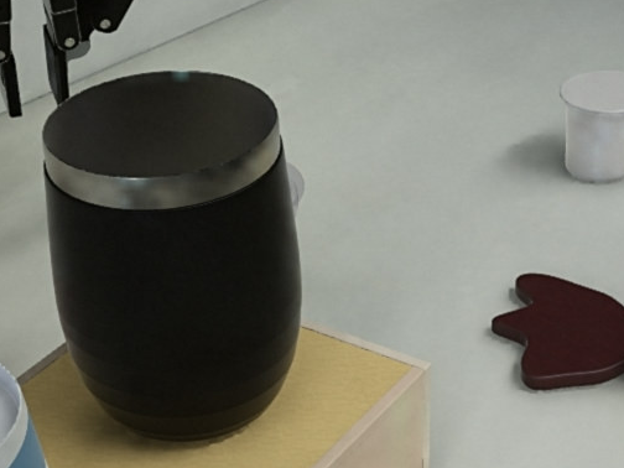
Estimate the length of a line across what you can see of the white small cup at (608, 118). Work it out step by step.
Physical size: about 6.0 cm
Opposite edges: (608, 70), (608, 180)
Size in the image = 180 - 70 = 110 px
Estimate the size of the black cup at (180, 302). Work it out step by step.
Physical size: about 12.9 cm
Opposite edges: (151, 72), (198, 440)
Size in the image = sqrt((198 - 151)^2 + (440 - 72)^2) = 371 px
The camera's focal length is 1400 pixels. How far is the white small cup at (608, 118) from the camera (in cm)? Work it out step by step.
Depth = focal length * physical size / size in the image = 1400 * 6.0 / 110 = 76.4 cm
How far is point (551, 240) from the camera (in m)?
0.709
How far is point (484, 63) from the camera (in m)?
0.877
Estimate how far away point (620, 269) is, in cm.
68.5
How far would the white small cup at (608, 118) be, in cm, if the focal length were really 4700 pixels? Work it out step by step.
Depth = focal length * physical size / size in the image = 4700 * 6.0 / 110 = 256.4 cm
